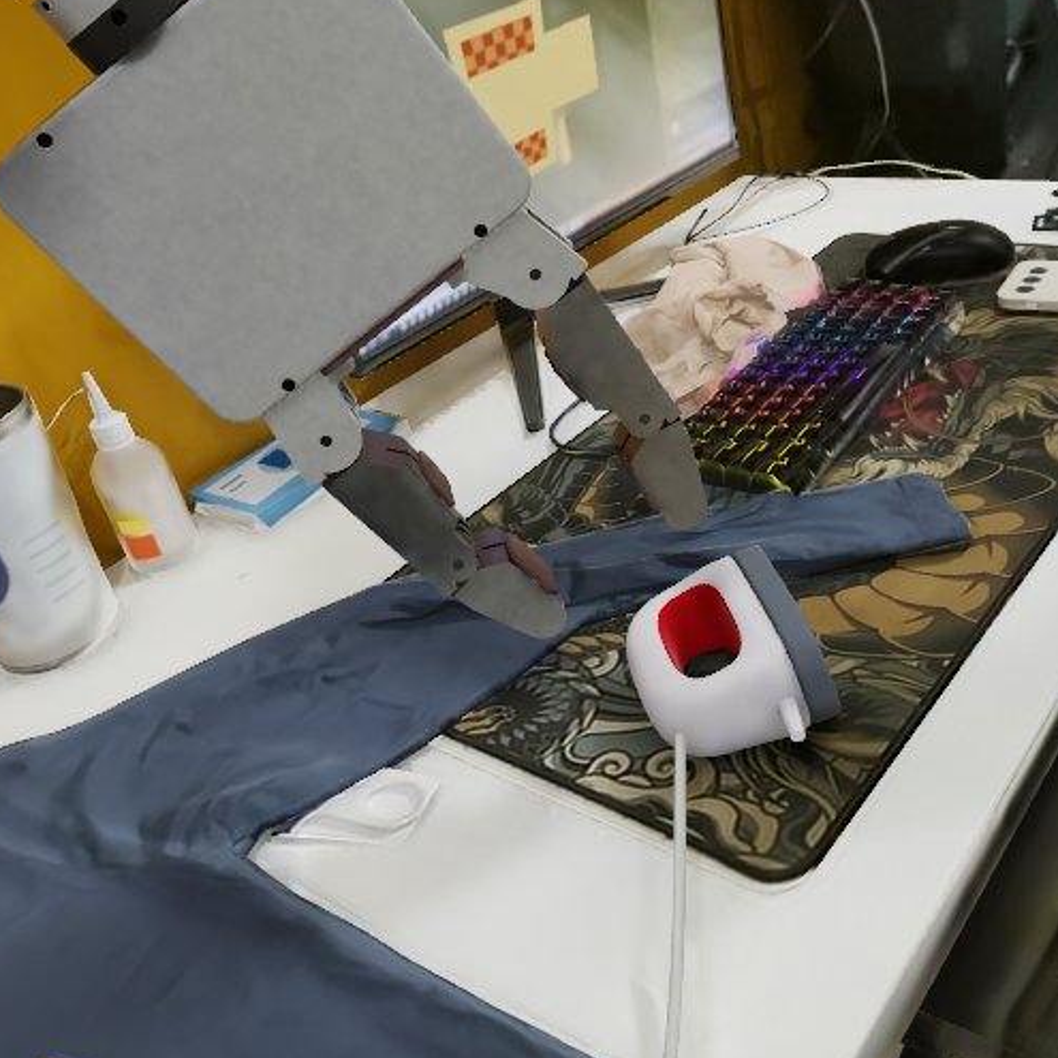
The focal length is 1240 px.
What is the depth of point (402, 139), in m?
0.45
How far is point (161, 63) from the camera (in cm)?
42.0
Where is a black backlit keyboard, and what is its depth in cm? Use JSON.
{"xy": [761, 458], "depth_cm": 77.4}
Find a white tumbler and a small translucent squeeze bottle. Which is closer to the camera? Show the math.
White tumbler: pixel (11, 556), depth ≈ 73.0 cm
Small translucent squeeze bottle: pixel (129, 479), depth ≈ 82.1 cm
Comparison: 73.0 < 82.1
Closer: white tumbler
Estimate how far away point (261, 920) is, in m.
0.55
